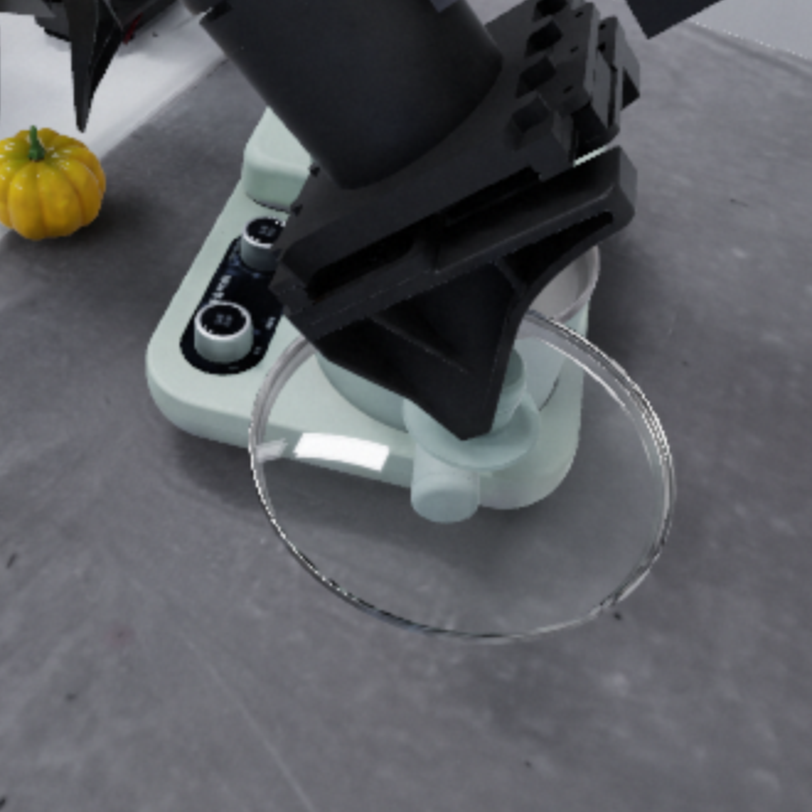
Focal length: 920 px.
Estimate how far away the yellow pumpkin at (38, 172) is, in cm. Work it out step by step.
Real size ≈ 8.1 cm
Endpoints: (19, 133), (69, 233)
Size in pixels = √((69 - 19)² + (233 - 133)²) = 112 px
Distance = focal length · real size / size in pixels = 920 · 8.1 / 112 = 66.5 cm
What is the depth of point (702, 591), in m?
0.54
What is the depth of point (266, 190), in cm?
63.6
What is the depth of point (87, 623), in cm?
47.8
